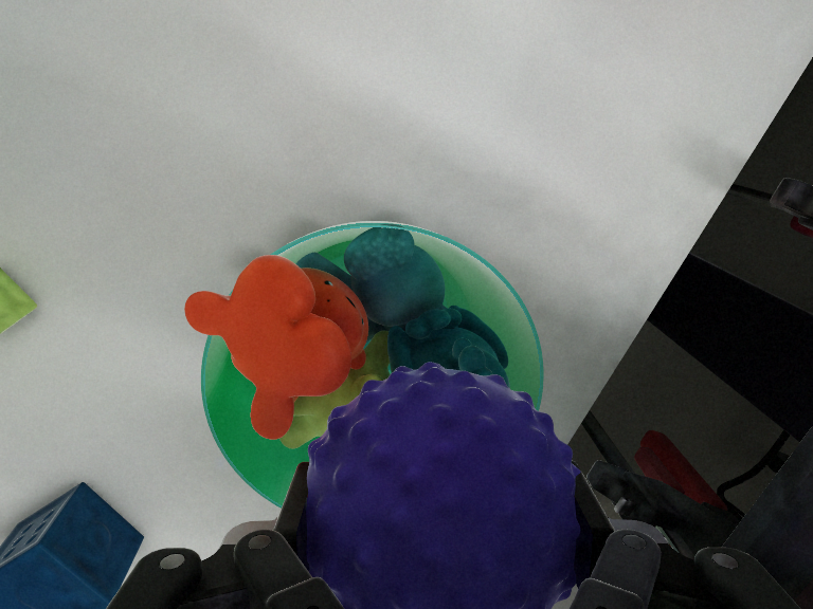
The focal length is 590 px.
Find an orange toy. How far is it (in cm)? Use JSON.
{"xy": [299, 350], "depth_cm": 21.5}
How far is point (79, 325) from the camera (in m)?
0.324
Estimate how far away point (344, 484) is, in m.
0.147
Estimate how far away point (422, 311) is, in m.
0.286
